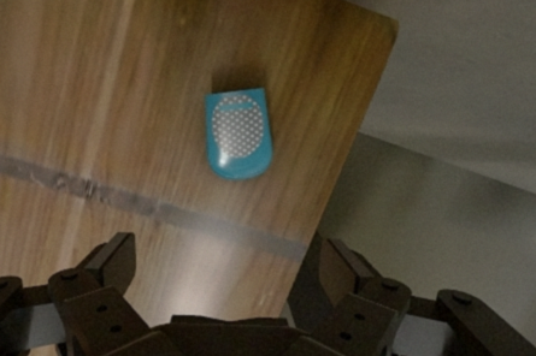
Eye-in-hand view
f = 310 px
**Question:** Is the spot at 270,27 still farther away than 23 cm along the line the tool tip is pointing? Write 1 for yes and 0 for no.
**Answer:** 0

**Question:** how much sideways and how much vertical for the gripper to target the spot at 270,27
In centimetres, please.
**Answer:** Right: 3 cm, up: 13 cm.

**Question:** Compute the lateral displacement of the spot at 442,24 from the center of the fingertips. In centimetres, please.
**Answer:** Right: 16 cm.

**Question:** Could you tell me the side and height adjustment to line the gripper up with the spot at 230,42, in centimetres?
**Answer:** Right: 0 cm, up: 12 cm.

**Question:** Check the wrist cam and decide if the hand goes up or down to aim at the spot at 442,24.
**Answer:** Up.

